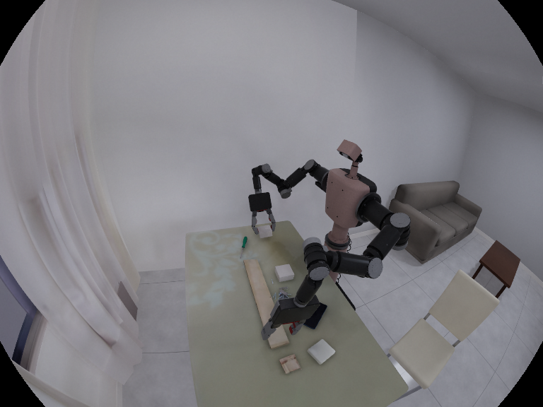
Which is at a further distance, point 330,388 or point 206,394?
point 330,388

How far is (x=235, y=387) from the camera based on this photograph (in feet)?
1.857

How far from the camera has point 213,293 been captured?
0.985 meters

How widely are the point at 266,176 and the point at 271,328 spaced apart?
99.4 centimetres

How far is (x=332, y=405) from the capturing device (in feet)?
1.628

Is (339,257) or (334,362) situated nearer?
(339,257)

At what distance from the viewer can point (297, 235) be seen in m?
1.486

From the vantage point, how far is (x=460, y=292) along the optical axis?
83.6cm

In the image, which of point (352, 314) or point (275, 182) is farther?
point (275, 182)

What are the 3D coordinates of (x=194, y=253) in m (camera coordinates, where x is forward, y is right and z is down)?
(1.247, -0.493, 0.317)

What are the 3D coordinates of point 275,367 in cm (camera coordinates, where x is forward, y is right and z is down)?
(65.9, 1.5, 65.3)

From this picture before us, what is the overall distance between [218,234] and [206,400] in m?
1.083

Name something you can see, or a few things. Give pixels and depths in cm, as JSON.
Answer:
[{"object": "light wooden plank", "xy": [264, 306], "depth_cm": 92.3}, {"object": "chair", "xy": [461, 297], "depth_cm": 82.6}]

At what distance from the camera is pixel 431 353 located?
0.816 m

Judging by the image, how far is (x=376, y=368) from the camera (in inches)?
24.20

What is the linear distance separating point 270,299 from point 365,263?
559 mm

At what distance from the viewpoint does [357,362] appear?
25.78 inches

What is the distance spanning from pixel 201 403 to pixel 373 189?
1.206 meters
